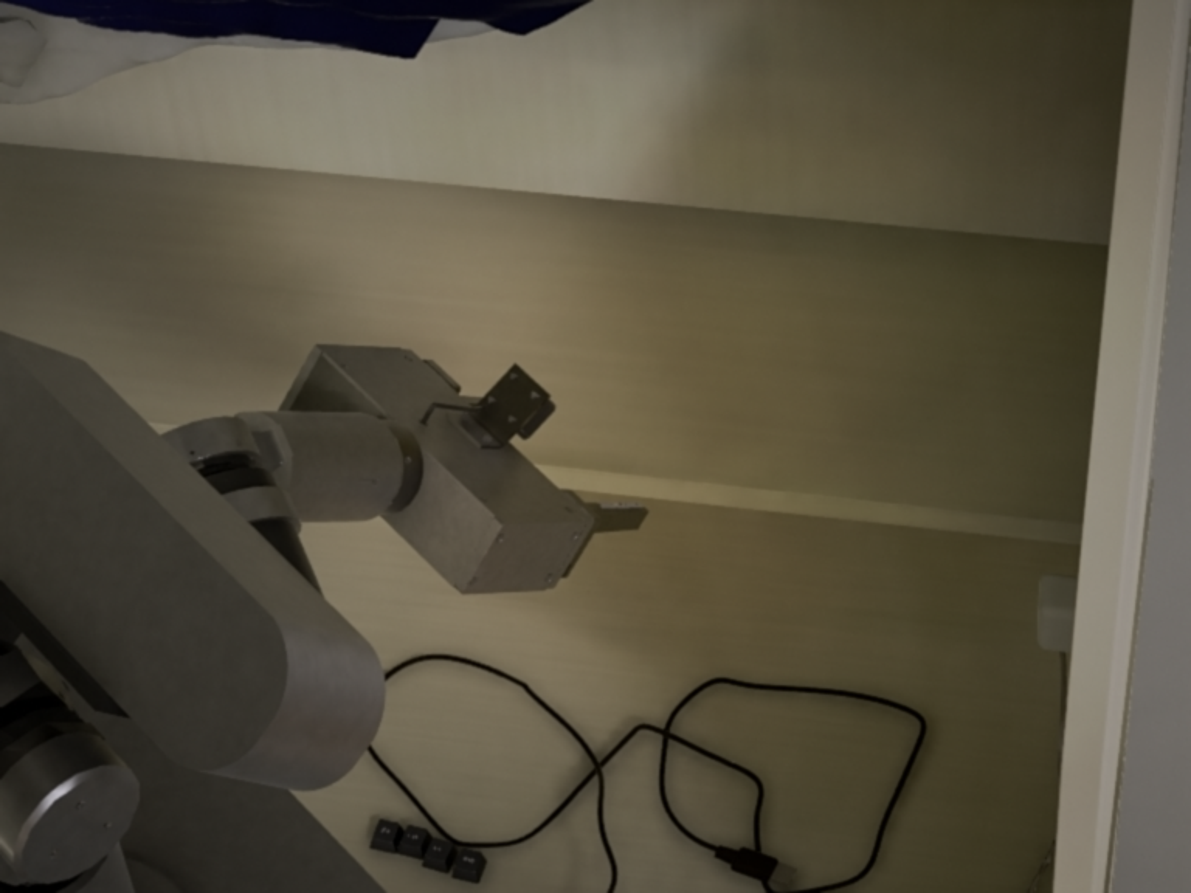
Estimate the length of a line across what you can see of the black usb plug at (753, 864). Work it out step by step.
True size ≈ 5.1 cm
Endpoints: (716, 851), (793, 878)
Size in pixels = sqrt((793 - 716)^2 + (878 - 851)^2) = 82 px
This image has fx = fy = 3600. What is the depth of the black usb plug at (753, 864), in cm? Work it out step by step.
Depth = focal length * true size / size in pixels = 3600 * 5.1 / 82 = 223.9 cm
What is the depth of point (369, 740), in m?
0.86
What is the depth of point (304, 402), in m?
1.77
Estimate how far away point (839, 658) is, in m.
2.30
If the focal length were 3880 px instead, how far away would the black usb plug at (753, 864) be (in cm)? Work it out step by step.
Depth = focal length * true size / size in pixels = 3880 * 5.1 / 82 = 241.3 cm
